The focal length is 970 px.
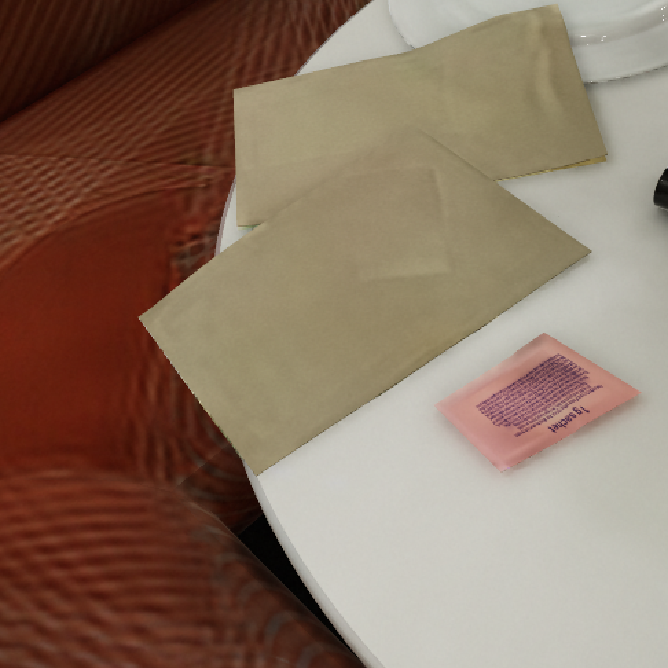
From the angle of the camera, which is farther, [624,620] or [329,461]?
[329,461]

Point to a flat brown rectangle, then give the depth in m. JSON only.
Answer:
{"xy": [492, 80], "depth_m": 0.478}

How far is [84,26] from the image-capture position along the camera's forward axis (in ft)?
3.407

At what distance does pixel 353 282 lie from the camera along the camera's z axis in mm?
403

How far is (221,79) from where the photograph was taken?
1.006 metres

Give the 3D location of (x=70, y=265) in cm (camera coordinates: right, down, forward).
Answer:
(-22.9, -5.9, 83.9)

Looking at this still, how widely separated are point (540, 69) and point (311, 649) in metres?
0.366

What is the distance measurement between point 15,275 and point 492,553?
629mm

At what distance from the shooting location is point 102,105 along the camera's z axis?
1006 millimetres

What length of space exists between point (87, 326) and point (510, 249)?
472 millimetres

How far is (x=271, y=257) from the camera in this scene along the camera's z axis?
41.8 cm

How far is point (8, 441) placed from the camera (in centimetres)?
71.6

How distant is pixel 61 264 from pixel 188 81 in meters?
0.277

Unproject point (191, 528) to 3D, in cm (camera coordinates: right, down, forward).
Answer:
(-9.8, 13.5, 66.4)

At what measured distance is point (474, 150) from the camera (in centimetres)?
45.0

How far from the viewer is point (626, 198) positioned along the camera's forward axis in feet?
1.373

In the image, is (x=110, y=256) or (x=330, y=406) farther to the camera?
(x=110, y=256)

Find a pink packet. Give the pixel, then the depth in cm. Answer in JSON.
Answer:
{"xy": [540, 418], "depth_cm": 34.6}

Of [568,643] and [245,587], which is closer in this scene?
[568,643]
